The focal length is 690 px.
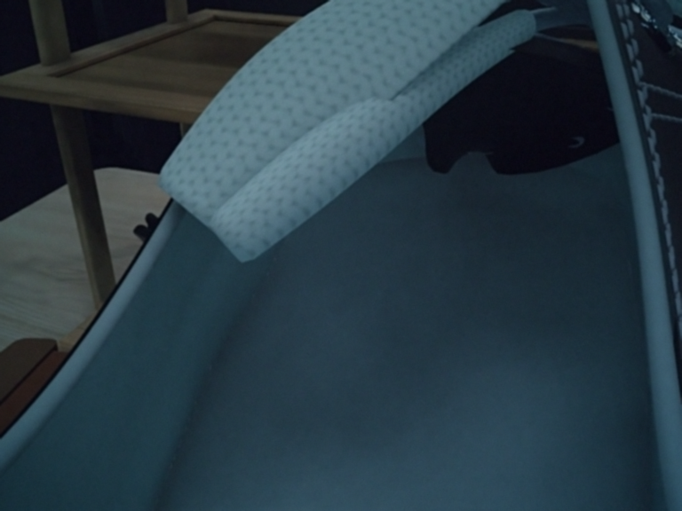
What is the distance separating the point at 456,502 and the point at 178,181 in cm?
5.4

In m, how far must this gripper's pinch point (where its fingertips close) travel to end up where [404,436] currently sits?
0.031

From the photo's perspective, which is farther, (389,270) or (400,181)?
(400,181)

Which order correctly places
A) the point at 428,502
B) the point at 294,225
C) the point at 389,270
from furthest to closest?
the point at 389,270
the point at 428,502
the point at 294,225

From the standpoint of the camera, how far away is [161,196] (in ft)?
2.236

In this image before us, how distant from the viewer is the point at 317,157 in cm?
6.1

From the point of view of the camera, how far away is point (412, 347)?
11.6 centimetres

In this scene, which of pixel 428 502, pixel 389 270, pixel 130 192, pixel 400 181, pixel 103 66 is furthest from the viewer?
pixel 130 192

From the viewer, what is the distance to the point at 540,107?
13.2 centimetres

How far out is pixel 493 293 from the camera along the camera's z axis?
0.431ft

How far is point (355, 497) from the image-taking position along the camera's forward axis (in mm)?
89

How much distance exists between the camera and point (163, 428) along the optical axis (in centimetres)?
9.0

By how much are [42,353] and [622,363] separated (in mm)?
87

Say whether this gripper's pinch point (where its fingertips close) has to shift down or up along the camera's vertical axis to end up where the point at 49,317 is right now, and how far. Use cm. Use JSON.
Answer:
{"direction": "down", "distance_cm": 2.9}

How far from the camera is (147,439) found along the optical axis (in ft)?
0.275

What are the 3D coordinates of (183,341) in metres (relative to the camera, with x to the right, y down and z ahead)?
(-0.021, 0.011, 0.090)

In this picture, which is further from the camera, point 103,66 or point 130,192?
point 130,192

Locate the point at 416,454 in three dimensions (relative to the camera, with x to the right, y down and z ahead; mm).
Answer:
(10, 27, 95)

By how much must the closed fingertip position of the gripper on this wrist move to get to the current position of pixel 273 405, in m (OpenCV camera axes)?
(-0.016, 0.007, 0.035)

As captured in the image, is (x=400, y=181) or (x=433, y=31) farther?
(x=400, y=181)

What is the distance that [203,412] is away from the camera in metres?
0.103

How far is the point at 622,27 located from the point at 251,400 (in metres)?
0.071

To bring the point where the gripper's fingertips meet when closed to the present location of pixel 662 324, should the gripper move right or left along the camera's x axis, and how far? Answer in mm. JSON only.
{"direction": "right", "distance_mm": 18}

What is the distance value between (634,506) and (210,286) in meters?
0.062

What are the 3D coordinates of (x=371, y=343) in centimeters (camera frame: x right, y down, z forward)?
(0.5, 1.5, 11.7)

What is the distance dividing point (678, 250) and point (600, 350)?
47 millimetres

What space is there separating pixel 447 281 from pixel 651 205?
0.075 metres
